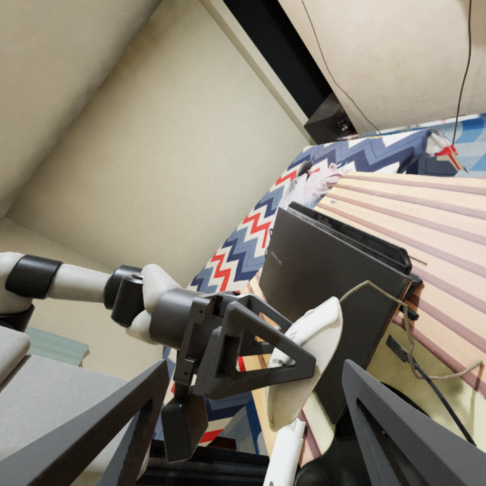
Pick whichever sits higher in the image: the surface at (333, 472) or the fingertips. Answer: The fingertips
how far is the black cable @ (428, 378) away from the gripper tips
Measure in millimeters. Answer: 184
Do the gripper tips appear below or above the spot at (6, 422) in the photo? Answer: Above
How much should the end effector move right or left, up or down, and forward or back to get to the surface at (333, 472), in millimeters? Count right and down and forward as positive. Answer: +93, +262, +96
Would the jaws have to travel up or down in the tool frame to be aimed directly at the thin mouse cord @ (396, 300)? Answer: down
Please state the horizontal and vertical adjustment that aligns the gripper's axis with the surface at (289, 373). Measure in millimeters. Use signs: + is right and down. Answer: +24, +49
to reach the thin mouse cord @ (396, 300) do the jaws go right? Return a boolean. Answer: True
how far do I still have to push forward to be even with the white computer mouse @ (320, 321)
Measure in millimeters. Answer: 66
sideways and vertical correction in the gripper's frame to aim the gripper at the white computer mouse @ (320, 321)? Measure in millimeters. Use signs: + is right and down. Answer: +51, +21
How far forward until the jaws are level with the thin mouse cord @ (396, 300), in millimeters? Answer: 86
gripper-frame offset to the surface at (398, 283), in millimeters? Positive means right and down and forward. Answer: +145, +12, +116
